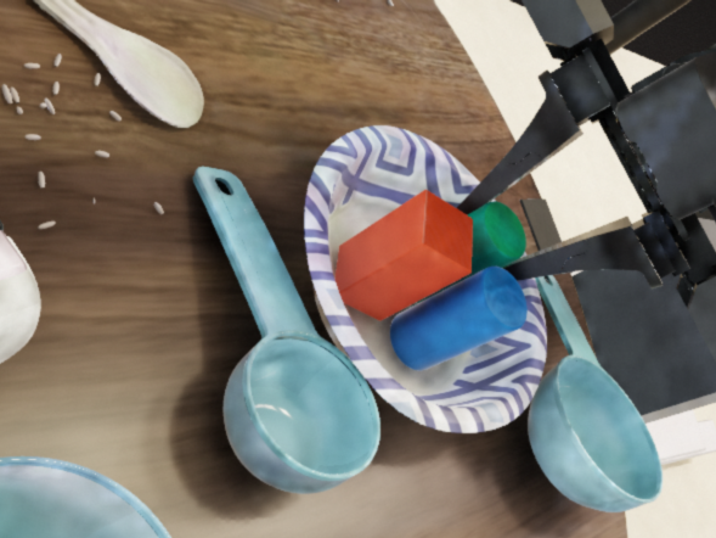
The blue block at (426, 347): how wide? Give it in mm. Answer in JSON.
Answer: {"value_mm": 29}
Based on this photo, what's the distance between the red-orange block at (390, 248) and the small teal measuring cup at (293, 435)? Give it in mm. Answer in JSON.
Answer: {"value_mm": 87}
